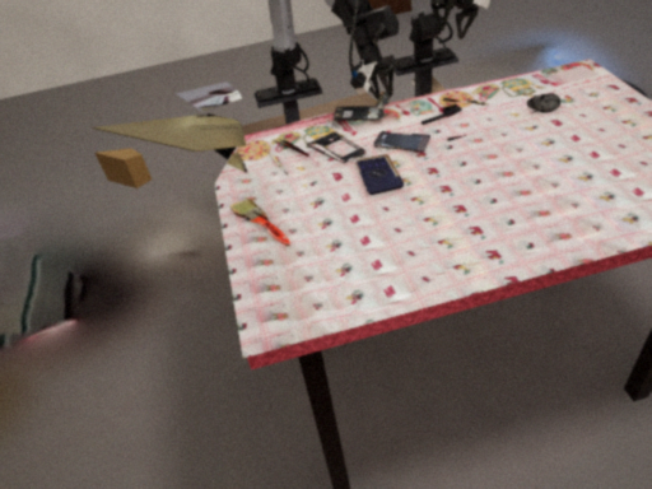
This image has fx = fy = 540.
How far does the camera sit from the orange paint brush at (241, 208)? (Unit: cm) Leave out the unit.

133

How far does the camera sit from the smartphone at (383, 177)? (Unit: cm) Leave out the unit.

136

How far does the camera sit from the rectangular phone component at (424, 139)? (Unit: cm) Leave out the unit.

147

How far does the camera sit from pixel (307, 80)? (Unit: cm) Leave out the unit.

172

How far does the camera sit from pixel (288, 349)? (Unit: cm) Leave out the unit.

104

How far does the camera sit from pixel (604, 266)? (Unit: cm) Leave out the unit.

112

